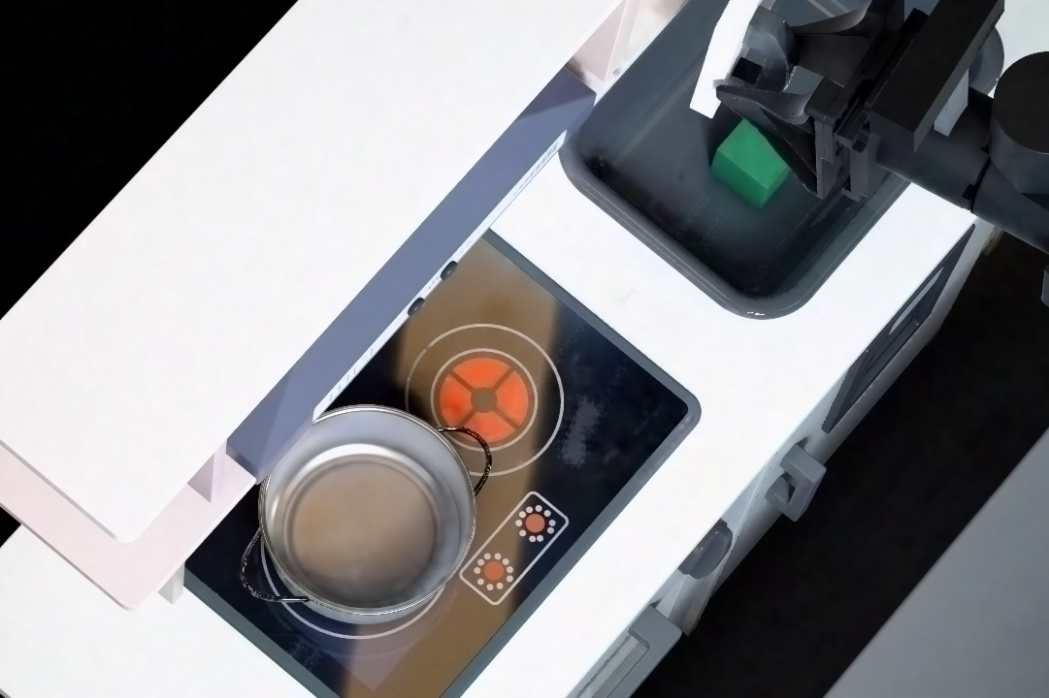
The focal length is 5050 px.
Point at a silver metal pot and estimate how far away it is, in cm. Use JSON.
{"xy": [352, 531], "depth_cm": 285.1}
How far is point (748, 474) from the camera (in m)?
2.891
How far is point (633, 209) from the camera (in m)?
2.931
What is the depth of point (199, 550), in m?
2.840
